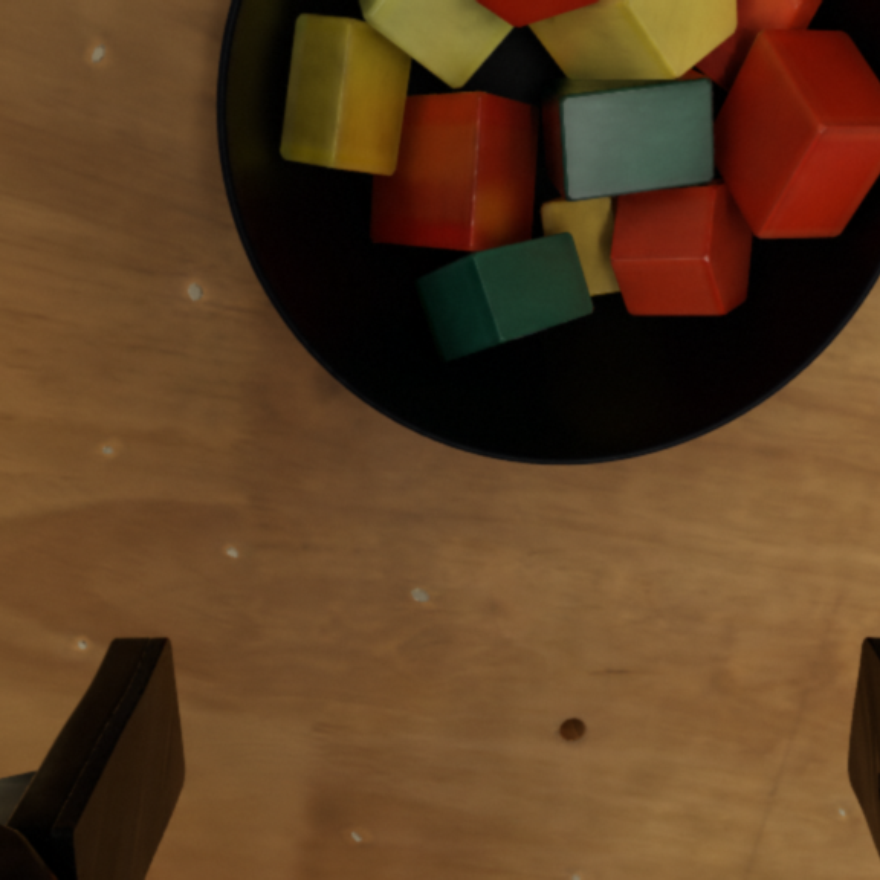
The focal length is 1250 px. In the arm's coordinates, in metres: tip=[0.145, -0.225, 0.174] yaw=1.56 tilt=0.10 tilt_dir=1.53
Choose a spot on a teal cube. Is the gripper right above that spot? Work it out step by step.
Teal cube: at (581, 147)
Spot straight below the gripper: (438, 295)
Offset right in the picture ≈ 0.037 m
Offset up in the picture ≈ 0.040 m
Picture right, in the arm's axes = (cos(yaw), sin(yaw)) = (cos(1.56), sin(1.56)) = (0.011, 1.000)
Picture up, in the arm's axes = (-sin(yaw), cos(yaw)) = (-1.000, 0.011)
Move = offset right · picture right + offset up · picture up = 0.037 · (0.011, 1.000) + 0.040 · (-1.000, 0.011) = (-0.040, 0.037) m
Target = tip + move = (0.145, -0.225) + (-0.040, 0.037) = (0.105, -0.188) m
Distance to move = √((-0.040)² + 0.037²) = 0.054 m
Lined up (within 0.02 m)? 0.054 ≥ 0.02, so no
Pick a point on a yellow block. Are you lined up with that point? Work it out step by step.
Yellow block: at (352, 129)
Spot straight below the gripper: (438, 295)
Offset right in the picture ≈ -0.021 m
Offset up in the picture ≈ 0.046 m
Picture right, in the arm's axes = (cos(yaw), sin(yaw)) = (cos(1.56), sin(1.56)) = (0.011, 1.000)
Picture up, in the arm's axes = (-sin(yaw), cos(yaw)) = (-1.000, 0.011)
Move = offset right · picture right + offset up · picture up = -0.021 · (0.011, 1.000) + 0.046 · (-1.000, 0.011) = (-0.046, -0.020) m
Target = tip + move = (0.145, -0.225) + (-0.046, -0.020) = (0.099, -0.245) m
Distance to move = √((-0.046)² + (-0.020)²) = 0.050 m
Lined up (within 0.02 m)? 0.050 ≥ 0.02, so no
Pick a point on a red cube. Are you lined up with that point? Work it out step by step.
Red cube: at (460, 197)
Spot straight below the gripper: (438, 295)
Offset right in the picture ≈ 0.005 m
Offset up in the picture ≈ 0.029 m
Picture right, in the arm's axes = (cos(yaw), sin(yaw)) = (cos(1.56), sin(1.56)) = (0.011, 1.000)
Picture up, in the arm's axes = (-sin(yaw), cos(yaw)) = (-1.000, 0.011)
Move = offset right · picture right + offset up · picture up = 0.005 · (0.011, 1.000) + 0.029 · (-1.000, 0.011) = (-0.029, 0.005) m
Target = tip + move = (0.145, -0.225) + (-0.029, 0.005) = (0.116, -0.220) m
Distance to move = √((-0.029)² + 0.005²) = 0.029 m
Lined up (within 0.02 m)? 0.029 ≥ 0.02, so no
